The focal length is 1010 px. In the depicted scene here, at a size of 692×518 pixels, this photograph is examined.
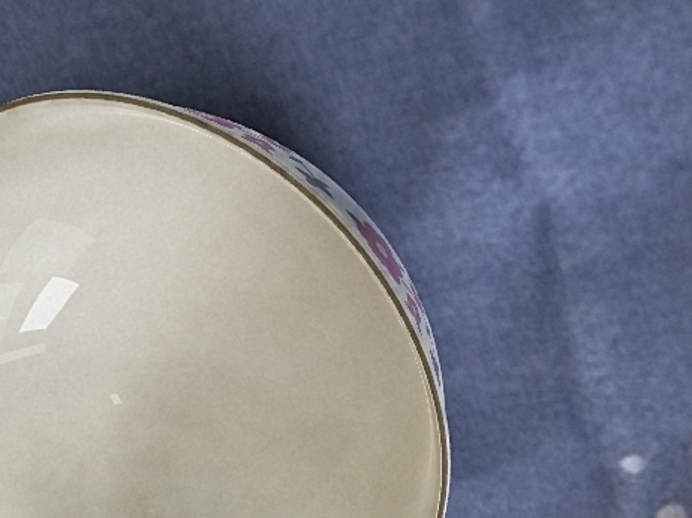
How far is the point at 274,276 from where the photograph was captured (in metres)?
0.170

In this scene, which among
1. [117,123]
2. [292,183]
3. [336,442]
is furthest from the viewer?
[336,442]

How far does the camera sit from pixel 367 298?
0.522ft

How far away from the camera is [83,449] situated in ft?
0.595

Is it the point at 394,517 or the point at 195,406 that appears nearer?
the point at 394,517

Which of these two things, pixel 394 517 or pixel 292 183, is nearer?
pixel 292 183

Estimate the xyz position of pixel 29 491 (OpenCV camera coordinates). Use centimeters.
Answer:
(-5.3, 3.9, 17.6)

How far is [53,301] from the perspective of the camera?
17.7 centimetres

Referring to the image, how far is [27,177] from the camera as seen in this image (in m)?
0.159

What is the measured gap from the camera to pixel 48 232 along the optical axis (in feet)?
0.558

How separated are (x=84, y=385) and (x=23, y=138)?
0.174 ft

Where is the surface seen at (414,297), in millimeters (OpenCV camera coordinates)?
(9, 5, 134)

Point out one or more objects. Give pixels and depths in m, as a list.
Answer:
- white floral bowl (211,324): 0.179 m

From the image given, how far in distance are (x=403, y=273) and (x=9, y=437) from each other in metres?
0.081

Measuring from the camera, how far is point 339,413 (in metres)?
0.171

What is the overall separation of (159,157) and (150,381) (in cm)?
4.5

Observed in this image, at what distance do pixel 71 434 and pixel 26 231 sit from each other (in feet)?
0.124

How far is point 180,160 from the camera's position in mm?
159
